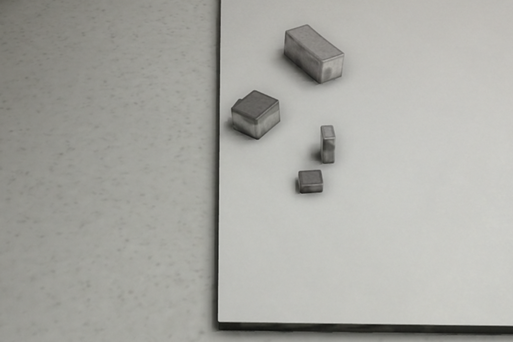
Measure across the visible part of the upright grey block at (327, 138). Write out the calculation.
Physical span ≈ 2.4 cm
Edge pixels: (327, 125), (327, 163)
Span in pixels = 163 - 125 = 38 px
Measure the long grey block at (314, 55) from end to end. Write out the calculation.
Physical span ≈ 5.1 cm
Edge pixels: (285, 31), (341, 76)
Span in pixels = √((341 - 285)² + (76 - 31)²) = 72 px
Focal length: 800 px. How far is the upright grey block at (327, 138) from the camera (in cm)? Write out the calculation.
Distance = focal length · physical span / span in pixels = 800 · 2.4 / 38 = 50.5 cm
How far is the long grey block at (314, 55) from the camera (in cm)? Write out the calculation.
Distance = focal length · physical span / span in pixels = 800 · 5.1 / 72 = 56.7 cm
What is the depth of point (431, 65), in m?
0.59
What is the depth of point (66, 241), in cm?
45.8
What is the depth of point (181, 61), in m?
0.59
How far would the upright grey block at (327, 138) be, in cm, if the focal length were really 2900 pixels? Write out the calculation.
Distance = focal length · physical span / span in pixels = 2900 · 2.4 / 38 = 183.2 cm
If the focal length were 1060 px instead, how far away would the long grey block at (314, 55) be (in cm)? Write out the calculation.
Distance = focal length · physical span / span in pixels = 1060 · 5.1 / 72 = 75.1 cm
